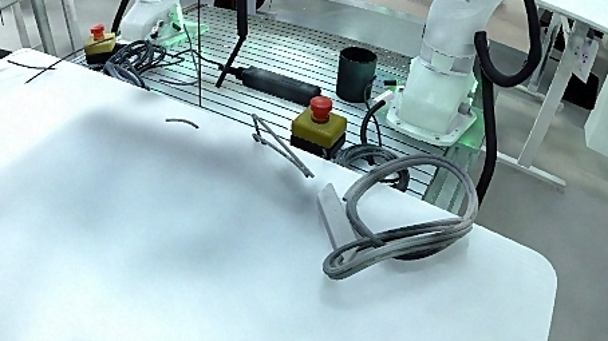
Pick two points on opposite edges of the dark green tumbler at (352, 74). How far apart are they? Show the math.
Real size ≈ 7.5 cm
Opposite edges: (337, 73), (373, 77)
Size in the image = sqrt((373 - 337)^2 + (77 - 73)^2) = 36 px
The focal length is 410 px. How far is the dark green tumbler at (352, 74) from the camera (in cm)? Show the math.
Distance from the camera = focal length * real size / size in the image = 410 * 7.5 / 36 = 85.4 cm
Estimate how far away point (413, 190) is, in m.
0.67
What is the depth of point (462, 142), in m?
0.76
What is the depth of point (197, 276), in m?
0.41
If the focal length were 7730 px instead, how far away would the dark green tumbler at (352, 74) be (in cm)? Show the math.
Distance from the camera = focal length * real size / size in the image = 7730 * 7.5 / 36 = 1610.4 cm
